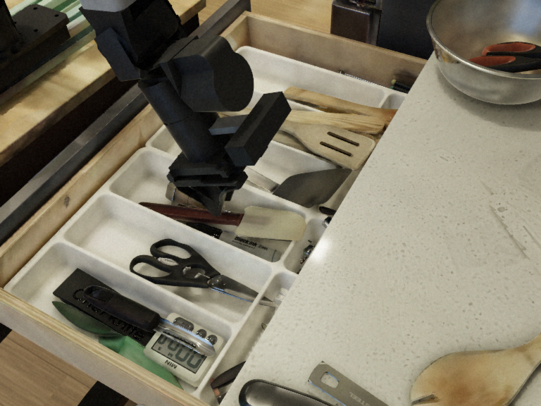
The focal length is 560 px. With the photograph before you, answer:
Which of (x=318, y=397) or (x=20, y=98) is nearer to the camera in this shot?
(x=318, y=397)

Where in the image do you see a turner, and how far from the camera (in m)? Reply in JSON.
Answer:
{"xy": [308, 188], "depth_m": 0.760}

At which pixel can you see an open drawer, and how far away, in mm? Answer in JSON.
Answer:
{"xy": [84, 169], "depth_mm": 740}

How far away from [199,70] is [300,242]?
10.86 inches

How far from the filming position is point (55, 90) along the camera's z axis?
767mm

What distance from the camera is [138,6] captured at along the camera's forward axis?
53.5 centimetres

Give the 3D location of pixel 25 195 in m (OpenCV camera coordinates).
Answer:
(-0.296, -0.009, 0.678)

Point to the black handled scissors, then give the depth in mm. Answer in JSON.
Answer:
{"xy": [176, 273], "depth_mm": 689}

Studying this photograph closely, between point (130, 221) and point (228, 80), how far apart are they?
319 millimetres

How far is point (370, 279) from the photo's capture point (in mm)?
534

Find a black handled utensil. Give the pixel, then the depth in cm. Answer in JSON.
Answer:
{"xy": [108, 298], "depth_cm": 68.0}

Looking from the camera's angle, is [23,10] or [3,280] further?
[23,10]

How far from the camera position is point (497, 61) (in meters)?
0.691

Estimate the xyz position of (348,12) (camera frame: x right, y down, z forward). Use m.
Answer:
(0.130, -0.317, 0.933)

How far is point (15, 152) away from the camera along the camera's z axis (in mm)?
713

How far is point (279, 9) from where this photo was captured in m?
2.505

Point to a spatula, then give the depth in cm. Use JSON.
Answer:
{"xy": [289, 226], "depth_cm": 71.4}

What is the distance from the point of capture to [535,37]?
73.4cm

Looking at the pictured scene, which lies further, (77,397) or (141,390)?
(77,397)

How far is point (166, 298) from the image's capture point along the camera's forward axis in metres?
0.665

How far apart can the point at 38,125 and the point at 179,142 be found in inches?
9.16

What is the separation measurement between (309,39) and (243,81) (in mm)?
423
